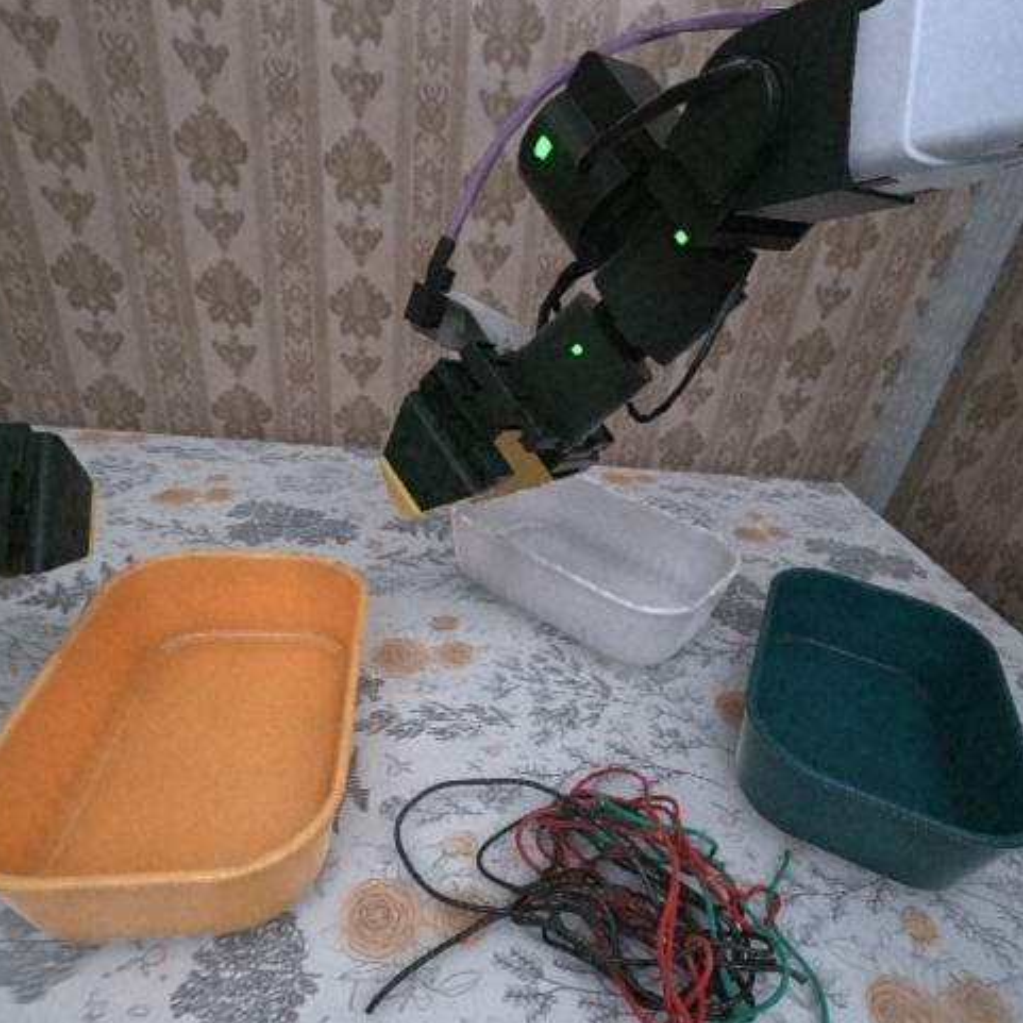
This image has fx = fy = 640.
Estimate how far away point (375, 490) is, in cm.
70.6
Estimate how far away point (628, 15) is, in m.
0.611
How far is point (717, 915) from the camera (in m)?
0.305
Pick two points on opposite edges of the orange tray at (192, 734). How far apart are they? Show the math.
Physical span ≈ 16.6 cm
Edge pixels: (0, 725), (348, 766)
Span in the image = sqrt((348 - 0)^2 + (766 - 725)^2) = 350 px
